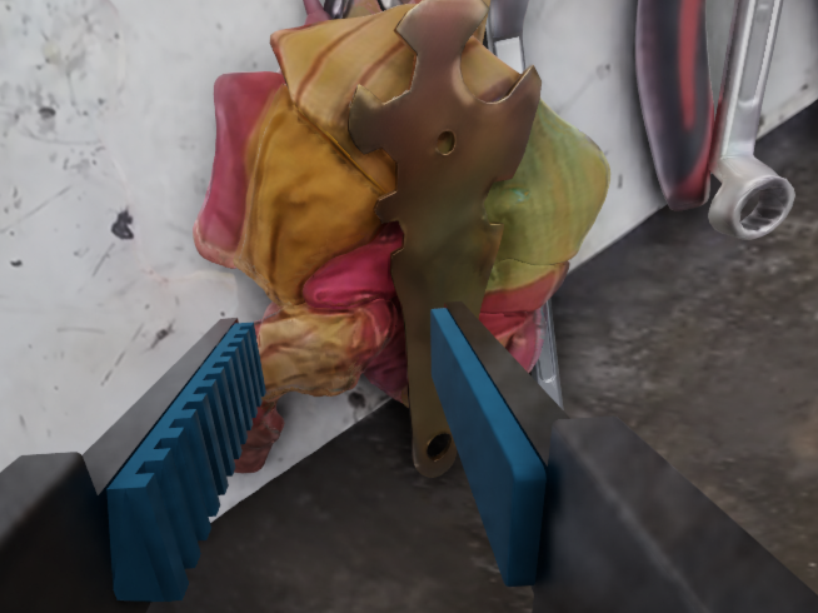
Question: What's the spacing between the jaw tips and the large silver ring spanner @ <749, 178>?
Answer: 13.6 cm

Question: What's the spacing between the jaw tips and the gold flat wrench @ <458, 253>?
Answer: 6.3 cm

Question: What's the spacing between the jaw tips and the spot at pixel <691, 308>?
Answer: 16.0 cm

